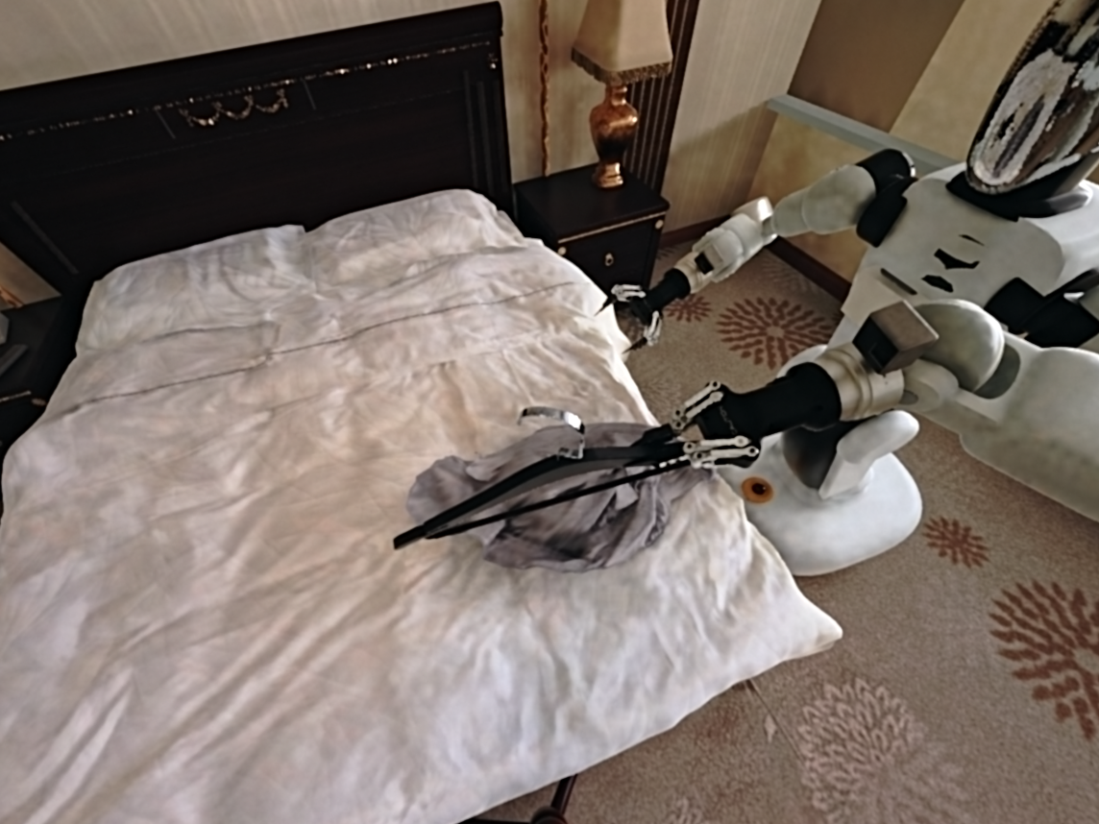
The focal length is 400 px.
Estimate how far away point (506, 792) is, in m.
0.695
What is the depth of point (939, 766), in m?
1.090
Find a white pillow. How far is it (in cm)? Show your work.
Pixel: (169, 295)
Edges: (84, 307), (312, 267)
Size in the image = sqrt((312 - 84)**2 + (307 - 267)**2) = 231 px
Real size ~ 83.1 cm
Distance = focal length * real size / size in the image = 400 * 83.1 / 231 = 143.9 cm
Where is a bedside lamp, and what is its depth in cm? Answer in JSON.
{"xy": [619, 47], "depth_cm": 137.4}
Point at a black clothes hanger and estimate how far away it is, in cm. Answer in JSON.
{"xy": [582, 462], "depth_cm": 38.2}
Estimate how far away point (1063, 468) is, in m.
0.334
